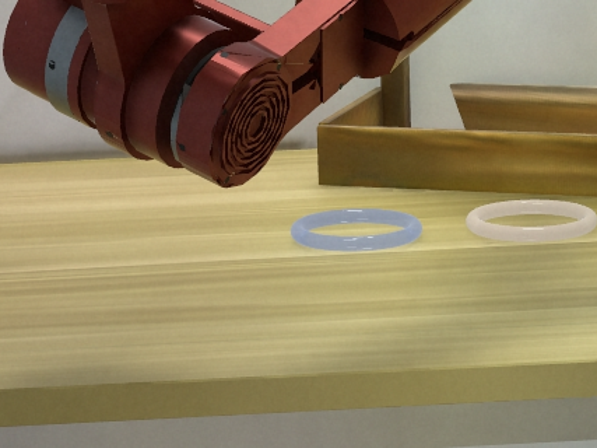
### Say the depth of the brown wooden jewelry stand at 505,156. (Unit: m)
Around 1.67 meters.

### Can you tell if the blue bracelet at 320,242 is more than 0.8 meters away from the camera? Yes or no?
Yes.

### What's the distance to the pale pink bracelet at 499,209 from the camera position? (Unit: m)
Around 1.62 meters.

### how far between the blue bracelet at 320,242 and the brown wooden jewelry stand at 505,156
(Unit: m)
Around 0.17 meters.

### Which would the camera see as farther away: pixel 319,153 or pixel 52,28?
Pixel 319,153.

### How far is pixel 80,77 from me, looking through this camera? (Unit: m)
Around 1.28 meters.

### Estimate depth: pixel 554,95. (Unit: m)
Around 1.80 meters.

